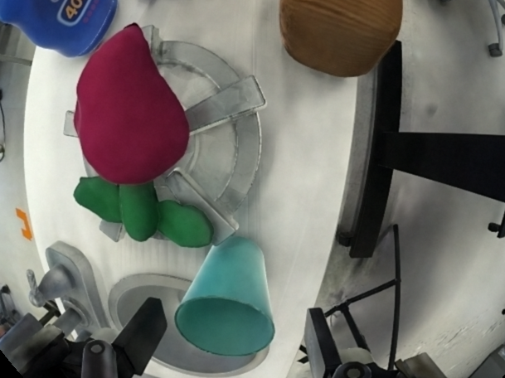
the surface at 164,357 approach depth from the gripper tips: 7.0 cm
fingertip move to the surface at 271,144 (L/R, U/D, F/B): right: 1.9 cm, up: 8.4 cm, forward: 4.8 cm
gap fingertips the surface at 264,28: 16.7 cm
Gripper-view vertical move to the surface at 164,357: down
side shift to align with the surface at 164,357: left: 10.0 cm
